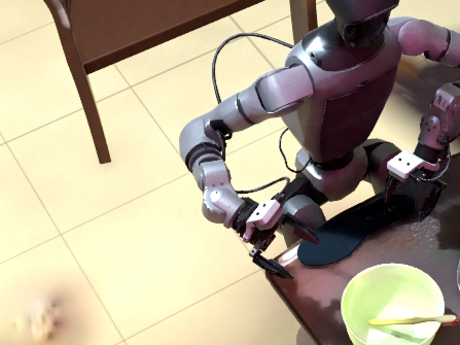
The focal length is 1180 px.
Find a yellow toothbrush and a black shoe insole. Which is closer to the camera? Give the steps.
Yellow toothbrush: pixel (446, 318), depth ≈ 207.5 cm
Black shoe insole: pixel (347, 240), depth ≈ 231.2 cm
Depths: 207.5 < 231.2
Answer: yellow toothbrush
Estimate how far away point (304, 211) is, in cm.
241.8
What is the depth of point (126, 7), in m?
3.266
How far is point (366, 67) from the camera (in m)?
2.151
